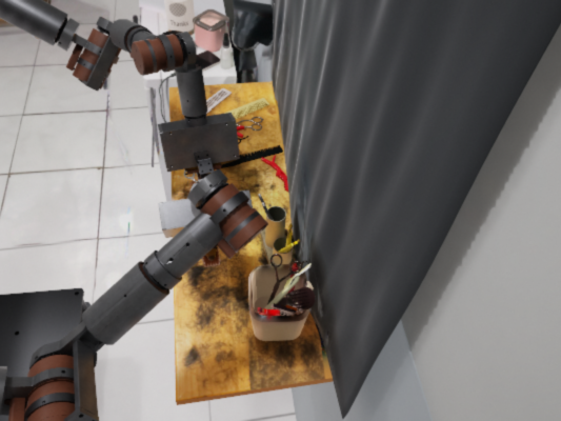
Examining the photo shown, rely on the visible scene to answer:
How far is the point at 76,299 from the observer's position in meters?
1.60

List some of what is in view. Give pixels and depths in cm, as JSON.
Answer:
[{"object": "black tail comb", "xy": [242, 160], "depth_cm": 121.8}, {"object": "dark brush", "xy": [299, 298], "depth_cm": 87.4}, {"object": "yellow comb", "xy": [241, 113], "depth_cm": 132.2}, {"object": "pink container", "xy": [215, 41], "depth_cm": 169.5}]

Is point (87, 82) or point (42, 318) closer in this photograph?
point (87, 82)

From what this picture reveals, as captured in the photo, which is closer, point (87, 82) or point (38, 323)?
point (87, 82)

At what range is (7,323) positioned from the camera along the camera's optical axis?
1.54m

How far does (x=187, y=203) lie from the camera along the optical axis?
81.1 cm

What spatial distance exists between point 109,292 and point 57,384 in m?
0.12

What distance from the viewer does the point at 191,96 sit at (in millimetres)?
938

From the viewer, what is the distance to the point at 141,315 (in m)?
0.67

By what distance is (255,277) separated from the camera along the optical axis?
93.1 centimetres

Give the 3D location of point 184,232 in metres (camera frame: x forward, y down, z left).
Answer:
(0.663, 0.028, 0.122)

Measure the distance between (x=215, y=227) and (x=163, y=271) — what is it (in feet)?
0.28

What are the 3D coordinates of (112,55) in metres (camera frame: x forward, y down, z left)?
(1.100, -0.328, 0.357)

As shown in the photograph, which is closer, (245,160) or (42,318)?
(245,160)

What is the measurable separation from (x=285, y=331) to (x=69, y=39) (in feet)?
2.43

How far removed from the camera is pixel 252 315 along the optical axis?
87.1 cm

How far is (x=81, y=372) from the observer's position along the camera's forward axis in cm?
62.4

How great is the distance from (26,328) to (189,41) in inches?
42.69
